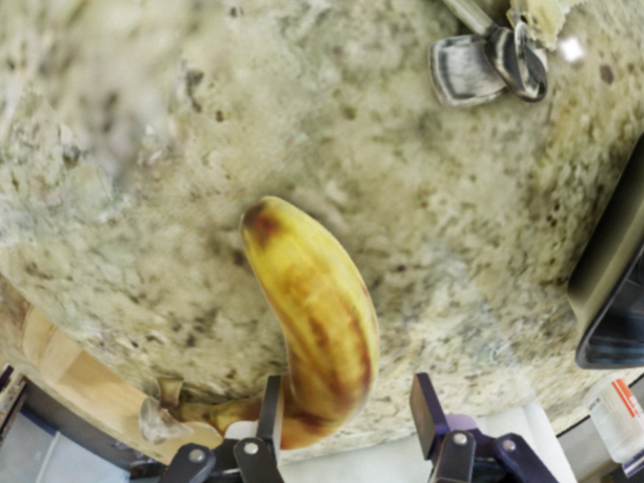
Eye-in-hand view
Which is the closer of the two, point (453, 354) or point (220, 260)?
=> point (220, 260)
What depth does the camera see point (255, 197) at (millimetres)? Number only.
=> 118
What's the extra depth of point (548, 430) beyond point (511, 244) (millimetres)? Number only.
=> 59
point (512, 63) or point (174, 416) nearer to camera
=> point (512, 63)
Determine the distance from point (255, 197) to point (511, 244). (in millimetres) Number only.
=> 115
